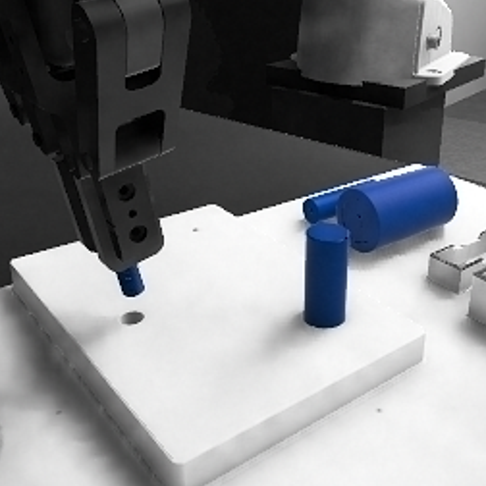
the blue short cylinder at x=324, y=307 how wide
Answer: 15 mm
how long is the thing, the blue short cylinder at x=324, y=307
Options: 19 mm | 39 mm | 9 mm | 4 mm
Answer: 39 mm
What is the true 3D distance from the large blue cylinder at x=423, y=201 to the blue short cylinder at x=324, y=307?
Options: 210 mm | 110 mm | 58 mm | 399 mm
Answer: 110 mm
